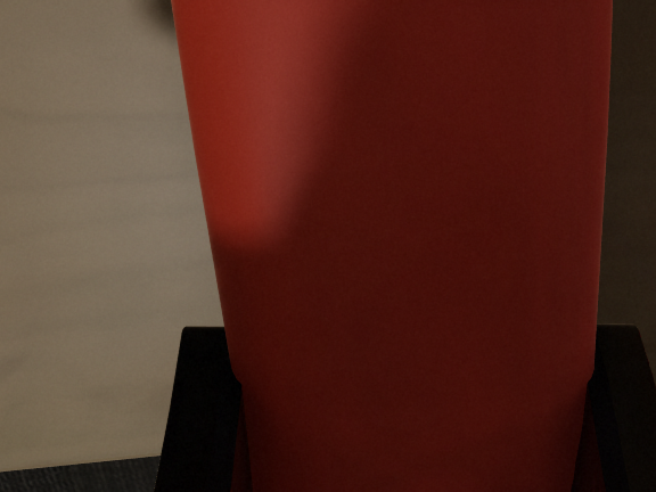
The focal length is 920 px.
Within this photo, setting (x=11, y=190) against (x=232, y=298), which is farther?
(x=11, y=190)

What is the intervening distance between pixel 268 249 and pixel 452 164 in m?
0.019

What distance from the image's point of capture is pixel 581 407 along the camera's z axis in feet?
0.311

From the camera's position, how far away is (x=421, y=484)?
96mm

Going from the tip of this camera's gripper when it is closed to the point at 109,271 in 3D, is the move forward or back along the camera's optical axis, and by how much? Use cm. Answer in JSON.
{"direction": "forward", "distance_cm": 7.0}

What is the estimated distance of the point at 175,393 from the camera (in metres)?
0.094

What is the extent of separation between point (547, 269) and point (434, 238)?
0.011 m

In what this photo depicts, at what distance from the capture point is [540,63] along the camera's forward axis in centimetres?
7.9

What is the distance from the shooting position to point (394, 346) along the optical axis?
0.295ft

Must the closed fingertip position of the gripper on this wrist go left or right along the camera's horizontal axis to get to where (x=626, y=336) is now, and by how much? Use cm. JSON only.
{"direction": "right", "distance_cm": 2.3}

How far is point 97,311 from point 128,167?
3.2 centimetres

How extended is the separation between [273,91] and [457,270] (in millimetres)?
24

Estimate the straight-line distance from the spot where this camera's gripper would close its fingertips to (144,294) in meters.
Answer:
0.086

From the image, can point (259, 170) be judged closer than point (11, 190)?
Yes

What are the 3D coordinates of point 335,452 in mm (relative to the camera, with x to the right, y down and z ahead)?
(1, 21, 95)

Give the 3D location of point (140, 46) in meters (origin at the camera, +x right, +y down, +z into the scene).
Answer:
(-0.032, -0.035, 0.160)

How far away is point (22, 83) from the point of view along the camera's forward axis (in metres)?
0.164

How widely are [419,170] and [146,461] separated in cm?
116.3

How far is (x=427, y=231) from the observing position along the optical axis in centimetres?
8.5

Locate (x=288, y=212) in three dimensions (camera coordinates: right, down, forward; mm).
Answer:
(-4, -3, 85)

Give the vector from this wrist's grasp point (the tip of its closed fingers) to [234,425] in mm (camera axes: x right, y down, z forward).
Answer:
(-19, 2, -19)

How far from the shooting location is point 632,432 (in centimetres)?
8.9

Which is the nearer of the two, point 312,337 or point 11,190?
point 312,337

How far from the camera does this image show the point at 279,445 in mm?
96
